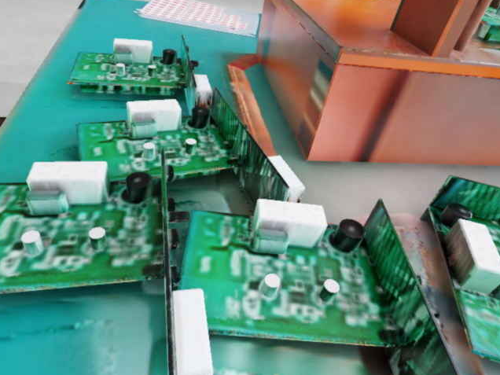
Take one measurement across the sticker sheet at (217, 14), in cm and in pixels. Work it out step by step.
Actual size ≈ 15.2 cm
Edges: (148, 2), (258, 22)
Size in pixels = sqrt((258 - 148)^2 + (22 - 2)^2) = 112 px
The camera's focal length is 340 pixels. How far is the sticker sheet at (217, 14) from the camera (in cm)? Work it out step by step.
Depth = focal length * actual size / size in pixels = 340 * 15.2 / 112 = 46.1 cm
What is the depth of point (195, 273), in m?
0.131
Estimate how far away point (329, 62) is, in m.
0.190
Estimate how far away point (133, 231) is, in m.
0.142
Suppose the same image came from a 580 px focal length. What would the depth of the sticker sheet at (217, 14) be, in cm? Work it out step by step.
Depth = focal length * actual size / size in pixels = 580 * 15.2 / 112 = 78.7 cm
